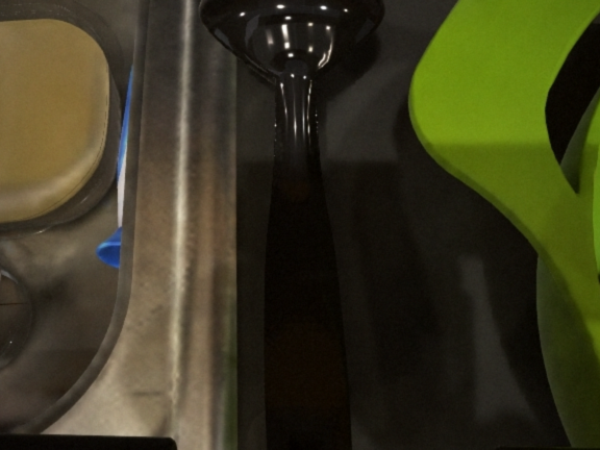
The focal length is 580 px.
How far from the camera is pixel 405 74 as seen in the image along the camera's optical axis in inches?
9.08

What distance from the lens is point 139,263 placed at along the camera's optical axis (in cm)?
20.7

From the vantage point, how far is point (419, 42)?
0.235m

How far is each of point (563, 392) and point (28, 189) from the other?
285 mm

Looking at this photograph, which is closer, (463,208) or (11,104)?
(463,208)

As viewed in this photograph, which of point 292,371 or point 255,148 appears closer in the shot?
point 292,371

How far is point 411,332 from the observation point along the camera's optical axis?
199 mm

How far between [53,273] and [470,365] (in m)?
0.252

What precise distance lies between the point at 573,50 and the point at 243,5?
0.138 meters

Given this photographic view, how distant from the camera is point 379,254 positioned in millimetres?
208

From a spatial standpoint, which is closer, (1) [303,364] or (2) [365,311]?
(1) [303,364]

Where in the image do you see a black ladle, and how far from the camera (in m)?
[300, 409], 0.149 m

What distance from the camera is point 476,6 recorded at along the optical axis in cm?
14.1

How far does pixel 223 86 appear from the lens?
8.92 inches

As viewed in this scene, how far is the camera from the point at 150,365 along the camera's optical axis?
19.6 cm

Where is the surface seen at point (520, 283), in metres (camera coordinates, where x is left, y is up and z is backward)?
(-0.076, -0.020, -0.203)

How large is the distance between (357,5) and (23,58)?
0.252 m

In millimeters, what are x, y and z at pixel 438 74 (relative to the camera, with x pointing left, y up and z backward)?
(-32, 35, -135)
